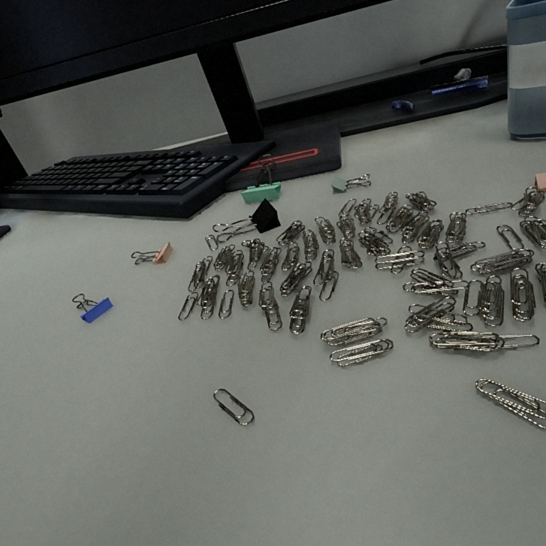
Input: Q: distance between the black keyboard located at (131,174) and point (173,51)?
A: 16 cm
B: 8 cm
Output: A
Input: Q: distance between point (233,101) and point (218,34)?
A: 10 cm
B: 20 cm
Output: A
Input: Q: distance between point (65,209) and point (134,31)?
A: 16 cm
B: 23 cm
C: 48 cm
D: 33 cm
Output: B
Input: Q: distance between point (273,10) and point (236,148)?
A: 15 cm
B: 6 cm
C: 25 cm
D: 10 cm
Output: A
